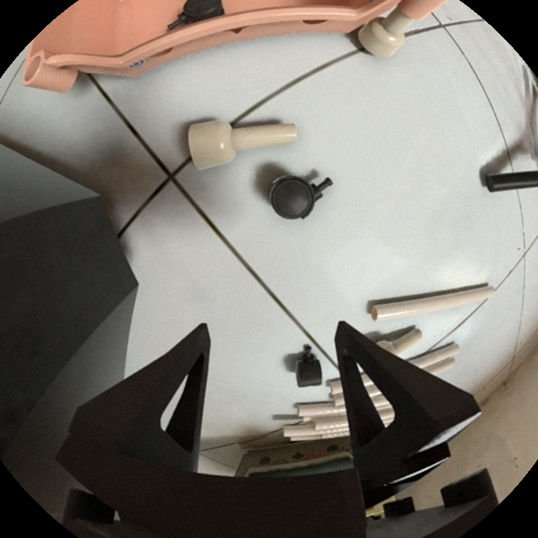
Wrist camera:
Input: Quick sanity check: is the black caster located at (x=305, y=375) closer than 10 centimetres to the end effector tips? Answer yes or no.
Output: no
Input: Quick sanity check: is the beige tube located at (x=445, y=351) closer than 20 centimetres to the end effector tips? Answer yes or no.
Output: no
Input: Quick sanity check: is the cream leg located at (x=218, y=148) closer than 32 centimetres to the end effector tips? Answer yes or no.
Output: yes
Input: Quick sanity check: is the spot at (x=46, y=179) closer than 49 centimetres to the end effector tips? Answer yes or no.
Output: yes
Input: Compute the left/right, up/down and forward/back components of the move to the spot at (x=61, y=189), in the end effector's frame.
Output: 16.8 centimetres left, 7.9 centimetres up, 5.9 centimetres forward
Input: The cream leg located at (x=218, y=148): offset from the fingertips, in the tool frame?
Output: 3.8 centimetres left, 8.6 centimetres up, 9.8 centimetres forward
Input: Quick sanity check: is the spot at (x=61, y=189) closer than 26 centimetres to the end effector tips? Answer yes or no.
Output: yes
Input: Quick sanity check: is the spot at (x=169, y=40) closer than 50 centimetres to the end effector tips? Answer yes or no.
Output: yes
